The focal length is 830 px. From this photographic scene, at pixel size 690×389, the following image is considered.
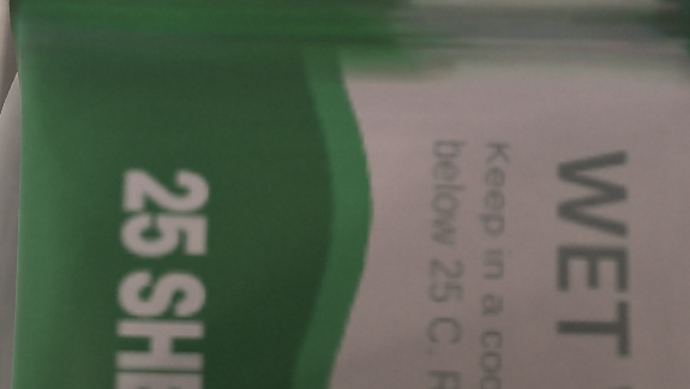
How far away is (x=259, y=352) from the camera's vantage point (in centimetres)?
8.9

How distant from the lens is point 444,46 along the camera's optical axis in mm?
101

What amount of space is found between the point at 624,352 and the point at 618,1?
45 mm

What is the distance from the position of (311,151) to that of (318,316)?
0.018 meters

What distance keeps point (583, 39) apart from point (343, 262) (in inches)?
1.66

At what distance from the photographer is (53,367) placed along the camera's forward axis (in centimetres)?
9.0

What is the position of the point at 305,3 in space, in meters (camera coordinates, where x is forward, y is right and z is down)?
(0.106, -0.005, -0.025)

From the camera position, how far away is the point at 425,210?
0.089m

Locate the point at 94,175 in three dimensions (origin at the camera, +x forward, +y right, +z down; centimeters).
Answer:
(9.1, -2.7, -0.2)

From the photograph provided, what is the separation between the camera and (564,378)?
0.088 m

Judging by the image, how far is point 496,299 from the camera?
0.291ft

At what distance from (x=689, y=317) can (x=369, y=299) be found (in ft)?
0.119

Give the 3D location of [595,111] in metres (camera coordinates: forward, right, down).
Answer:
(0.094, 0.029, -0.010)

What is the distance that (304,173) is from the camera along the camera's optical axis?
89mm

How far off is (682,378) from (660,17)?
0.045 metres

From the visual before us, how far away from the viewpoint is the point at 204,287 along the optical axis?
8.8cm

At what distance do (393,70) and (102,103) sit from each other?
33 millimetres

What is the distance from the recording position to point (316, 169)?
8.9 centimetres
